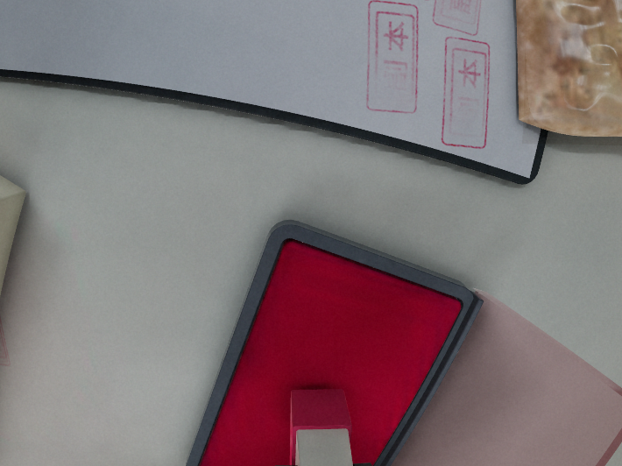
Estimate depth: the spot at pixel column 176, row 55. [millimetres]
137 millimetres
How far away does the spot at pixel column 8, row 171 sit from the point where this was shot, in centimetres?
14.7 centimetres
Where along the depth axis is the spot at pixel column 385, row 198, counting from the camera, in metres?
0.160 metres
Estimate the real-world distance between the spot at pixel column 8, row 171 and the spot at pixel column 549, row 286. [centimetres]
22.6 centimetres
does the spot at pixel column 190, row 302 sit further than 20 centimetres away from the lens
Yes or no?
no
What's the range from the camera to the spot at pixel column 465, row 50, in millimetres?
143 millimetres
